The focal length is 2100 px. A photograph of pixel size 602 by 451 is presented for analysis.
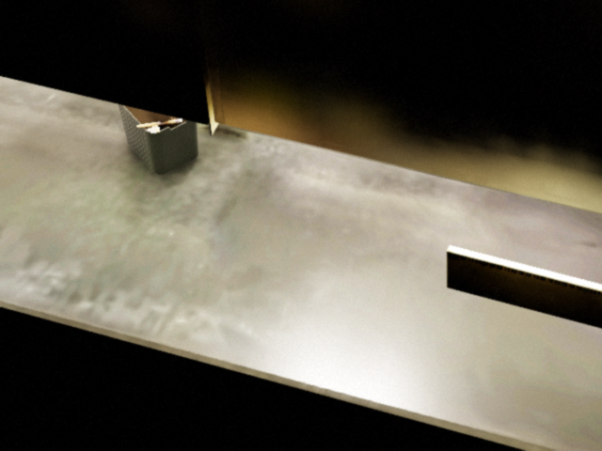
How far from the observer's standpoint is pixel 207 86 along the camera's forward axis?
127.88 inches

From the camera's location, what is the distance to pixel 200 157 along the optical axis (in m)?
4.104

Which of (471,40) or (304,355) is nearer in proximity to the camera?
(471,40)

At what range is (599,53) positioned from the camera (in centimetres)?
288.4

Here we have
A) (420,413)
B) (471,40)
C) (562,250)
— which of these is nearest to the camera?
(471,40)

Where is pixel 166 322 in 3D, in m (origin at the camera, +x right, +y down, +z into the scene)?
(-0.246, 0.177, 3.815)

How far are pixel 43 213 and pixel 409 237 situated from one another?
0.707 metres

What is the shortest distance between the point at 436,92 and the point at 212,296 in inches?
36.53

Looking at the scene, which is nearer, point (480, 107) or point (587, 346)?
point (480, 107)

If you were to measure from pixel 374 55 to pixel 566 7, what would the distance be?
0.331 m

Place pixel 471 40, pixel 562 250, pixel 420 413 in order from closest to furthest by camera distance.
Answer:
pixel 471 40
pixel 420 413
pixel 562 250

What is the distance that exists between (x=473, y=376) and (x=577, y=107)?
833 mm

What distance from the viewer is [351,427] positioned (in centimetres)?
375.0

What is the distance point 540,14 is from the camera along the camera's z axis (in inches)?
113.21

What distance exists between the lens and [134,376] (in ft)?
12.801

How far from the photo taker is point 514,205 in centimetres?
395.7

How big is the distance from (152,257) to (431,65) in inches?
41.59

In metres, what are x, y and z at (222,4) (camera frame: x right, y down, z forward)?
(-0.116, -0.328, 3.103)

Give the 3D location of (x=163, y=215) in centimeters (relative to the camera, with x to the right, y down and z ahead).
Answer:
(-26.3, -1.9, 400.2)

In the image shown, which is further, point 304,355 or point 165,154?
point 165,154

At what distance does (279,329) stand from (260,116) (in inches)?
25.37

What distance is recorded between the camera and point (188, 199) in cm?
402.6

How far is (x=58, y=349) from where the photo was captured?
12.908 feet
